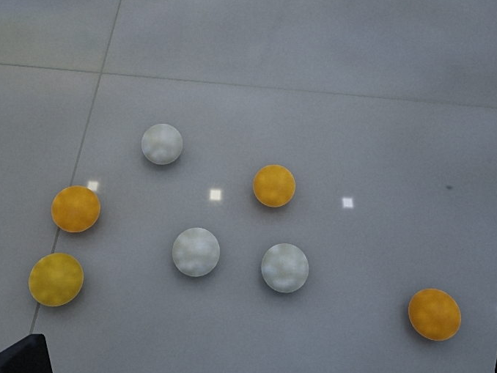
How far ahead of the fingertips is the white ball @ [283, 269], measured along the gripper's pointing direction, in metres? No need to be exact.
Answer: around 0.24 m
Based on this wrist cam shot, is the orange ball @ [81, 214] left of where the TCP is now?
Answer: yes
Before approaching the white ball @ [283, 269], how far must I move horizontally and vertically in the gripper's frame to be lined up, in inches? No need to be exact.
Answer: 1 in to the right / 6 in down
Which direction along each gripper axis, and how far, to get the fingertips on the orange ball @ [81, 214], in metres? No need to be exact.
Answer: 0.15 m to the left / 0.11 m down / 0.26 m forward
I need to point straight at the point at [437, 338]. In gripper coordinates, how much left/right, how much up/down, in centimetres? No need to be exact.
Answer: 15 cm to the right / 20 cm down
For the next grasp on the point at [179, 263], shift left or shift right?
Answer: left
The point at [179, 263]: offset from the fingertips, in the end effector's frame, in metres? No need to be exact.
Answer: 0.06 m to the left / 0.14 m down / 0.24 m forward
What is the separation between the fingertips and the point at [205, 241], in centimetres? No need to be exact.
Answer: around 28 cm
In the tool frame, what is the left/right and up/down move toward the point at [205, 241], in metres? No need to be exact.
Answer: 0.04 m to the left / 0.13 m down
